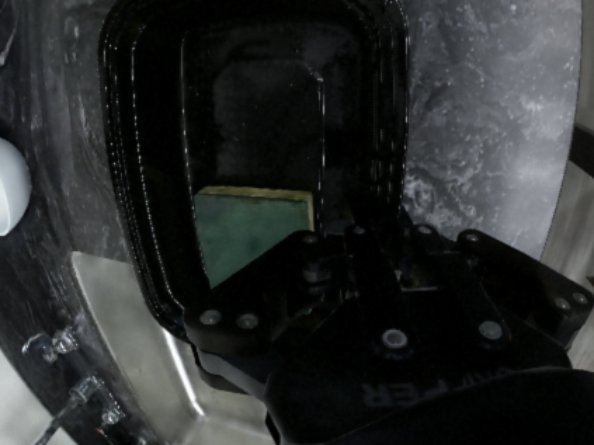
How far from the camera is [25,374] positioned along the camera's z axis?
1.273 feet

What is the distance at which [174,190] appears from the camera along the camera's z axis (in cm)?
21.3

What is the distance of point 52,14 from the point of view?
0.700 ft

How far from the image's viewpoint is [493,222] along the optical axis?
8.23 inches

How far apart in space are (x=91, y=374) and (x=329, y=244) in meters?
0.53

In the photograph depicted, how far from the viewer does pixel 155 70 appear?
17.1 centimetres

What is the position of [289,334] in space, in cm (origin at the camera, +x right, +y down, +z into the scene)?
(-0.4, 7.3, 22.0)

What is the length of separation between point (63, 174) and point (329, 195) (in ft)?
0.88

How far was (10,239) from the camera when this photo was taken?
371 mm

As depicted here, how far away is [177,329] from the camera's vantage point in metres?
0.22

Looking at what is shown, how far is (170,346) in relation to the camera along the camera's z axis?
0.60 m

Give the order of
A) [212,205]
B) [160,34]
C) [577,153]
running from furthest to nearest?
[577,153], [212,205], [160,34]

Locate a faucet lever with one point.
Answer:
(51, 357)

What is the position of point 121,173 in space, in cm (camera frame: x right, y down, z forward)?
(-9.9, -2.7, 17.8)

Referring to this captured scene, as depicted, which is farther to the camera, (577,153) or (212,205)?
(577,153)

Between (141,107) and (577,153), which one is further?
(577,153)

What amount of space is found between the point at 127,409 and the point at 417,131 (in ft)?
2.09

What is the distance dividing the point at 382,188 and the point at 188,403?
2.418ft
